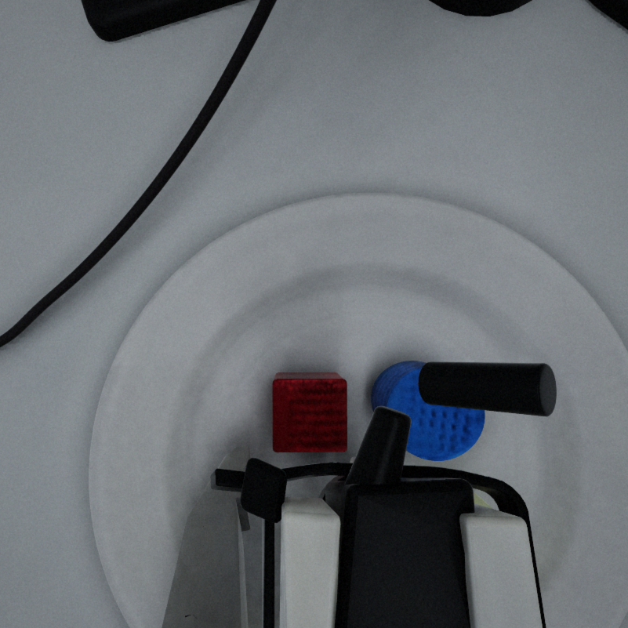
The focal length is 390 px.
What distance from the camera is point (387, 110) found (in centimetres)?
13.4

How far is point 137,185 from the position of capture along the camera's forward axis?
127 mm

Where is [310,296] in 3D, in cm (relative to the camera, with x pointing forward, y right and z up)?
(12.8, -0.1, 0.6)

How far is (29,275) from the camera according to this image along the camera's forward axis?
12.3 centimetres

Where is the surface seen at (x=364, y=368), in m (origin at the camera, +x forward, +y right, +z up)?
(0.127, 0.016, -0.018)

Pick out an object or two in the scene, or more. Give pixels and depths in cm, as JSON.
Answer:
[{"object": "red cube", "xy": [295, 403], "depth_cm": 10.5}, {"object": "black cable", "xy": [264, 5], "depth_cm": 8.5}]

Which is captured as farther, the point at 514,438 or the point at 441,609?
the point at 514,438

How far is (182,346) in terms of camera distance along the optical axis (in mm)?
116

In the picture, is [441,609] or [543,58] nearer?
[441,609]

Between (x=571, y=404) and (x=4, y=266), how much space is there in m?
0.188

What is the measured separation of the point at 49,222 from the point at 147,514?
0.327 ft

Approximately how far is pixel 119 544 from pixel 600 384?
152mm

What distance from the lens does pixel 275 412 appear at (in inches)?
4.10

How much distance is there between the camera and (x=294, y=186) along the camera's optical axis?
0.427ft

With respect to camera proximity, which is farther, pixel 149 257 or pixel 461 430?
pixel 149 257

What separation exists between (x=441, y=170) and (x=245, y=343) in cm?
8.7

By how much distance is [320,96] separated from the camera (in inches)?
5.21

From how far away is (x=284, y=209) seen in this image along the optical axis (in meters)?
0.116
